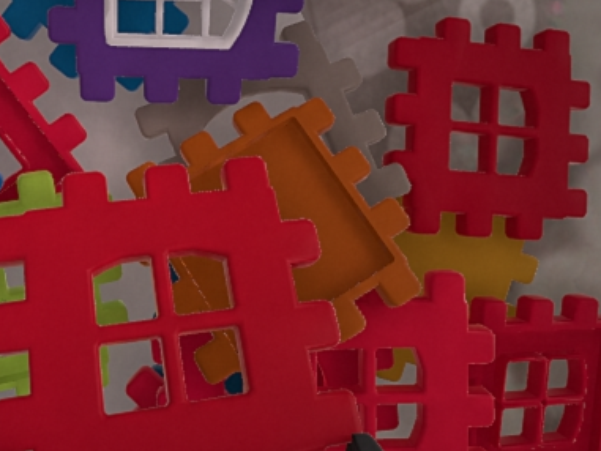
(1) How distant is the red waffle block near <62, 237> from the purple waffle block near <251, 32> in centimeters?
Solution: Approx. 6.4cm
(2) What depth does the camera see the purple waffle block near <251, 32> at in centimeters?
Solution: Approx. 13.3cm
(3) Looking at this photo, what's the depth of the surface at <229, 352> in centimeters?
Solution: Approx. 12.9cm
(4) Which is farther away in this picture, the red waffle block near <62, 237> or the surface at <567, 311>?
Solution: The surface at <567, 311>
(5) Checking: how far is the surface at <467, 344> from the surface at <29, 336> in centimeters?
Solution: Approx. 9.6cm
(6) What's the depth of the surface at <264, 357> in this frame in centimeters?
Solution: Approx. 10.0cm
(7) How far away does the surface at <317, 251> sit from the point where this was shot in centimeters?
Solution: Approx. 10.8cm
(8) Which is nearer in depth, the surface at <328, 171> or the surface at <29, 336>?
Solution: The surface at <29, 336>
